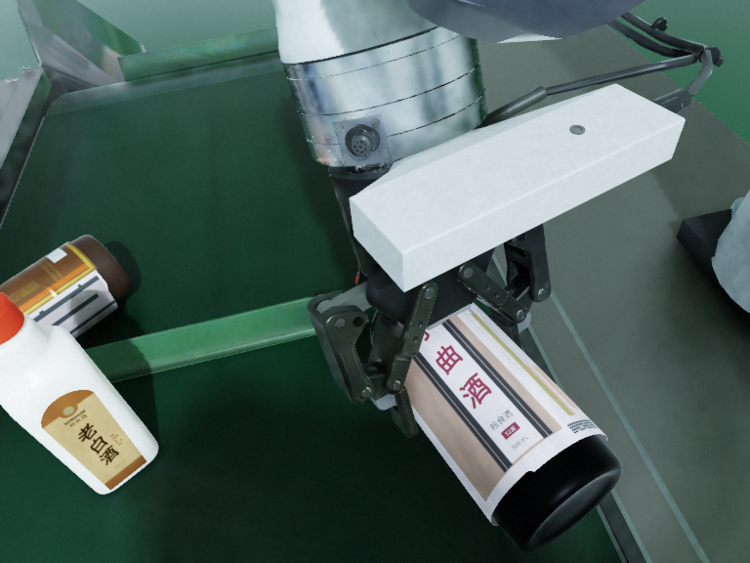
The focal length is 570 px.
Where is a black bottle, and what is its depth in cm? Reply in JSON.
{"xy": [541, 445], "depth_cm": 27.8}
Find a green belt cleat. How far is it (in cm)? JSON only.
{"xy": [229, 47], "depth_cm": 95.0}
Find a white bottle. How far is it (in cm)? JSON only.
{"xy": [94, 445], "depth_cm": 39.9}
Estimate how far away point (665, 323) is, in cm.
47.4
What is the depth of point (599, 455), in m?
0.278
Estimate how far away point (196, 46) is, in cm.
94.3
